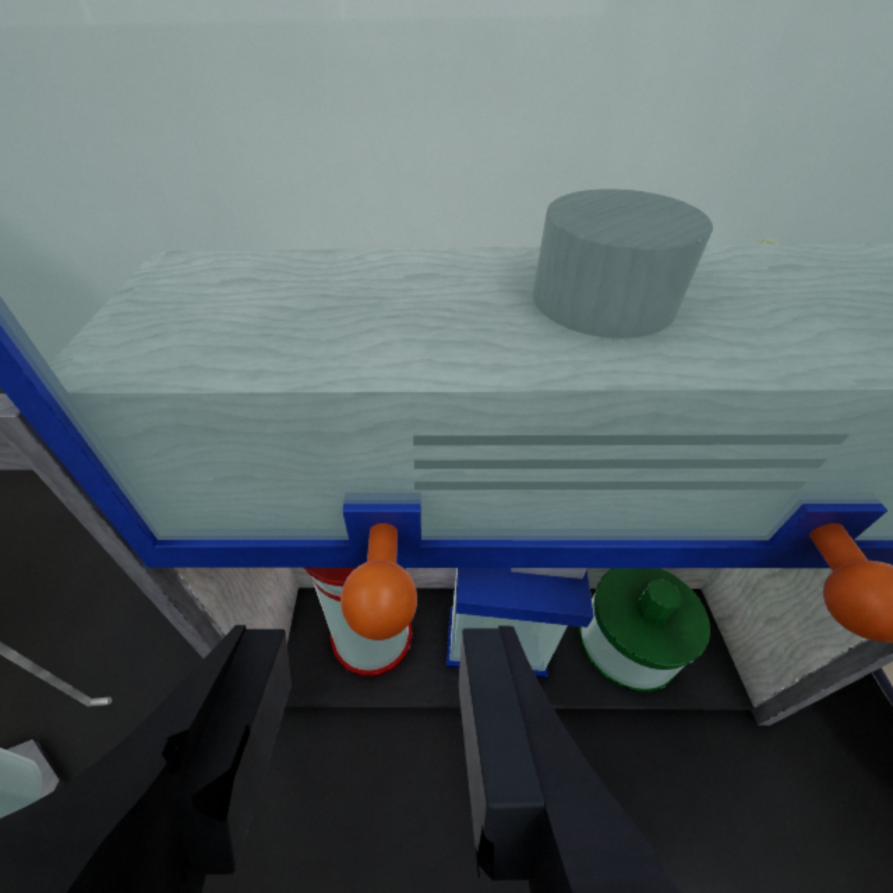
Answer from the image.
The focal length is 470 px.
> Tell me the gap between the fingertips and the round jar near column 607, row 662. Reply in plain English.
From the fingertips, the distance to the round jar near column 607, row 662 comes to 24.2 centimeters.
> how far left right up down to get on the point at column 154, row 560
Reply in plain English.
The gripper is lined up with the point at column 154, row 560 once it moves 8.1 centimeters left and 0.1 centimeters up.
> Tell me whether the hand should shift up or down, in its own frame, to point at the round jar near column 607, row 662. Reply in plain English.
To aim directly at the round jar near column 607, row 662, the end effector must shift, in its own frame, down.
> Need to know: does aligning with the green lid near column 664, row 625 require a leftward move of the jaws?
Nope
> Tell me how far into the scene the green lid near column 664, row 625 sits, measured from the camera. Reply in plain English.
The camera is separated from the green lid near column 664, row 625 by 29.2 centimeters.
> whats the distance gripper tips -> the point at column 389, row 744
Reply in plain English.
Distance from the fingertips to the point at column 389, row 744: 22.0 centimeters.
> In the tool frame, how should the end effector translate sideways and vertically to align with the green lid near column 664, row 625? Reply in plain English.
To line the gripper up with the green lid near column 664, row 625 in its own frame, it should move 16.5 centimeters right and 10.8 centimeters down.
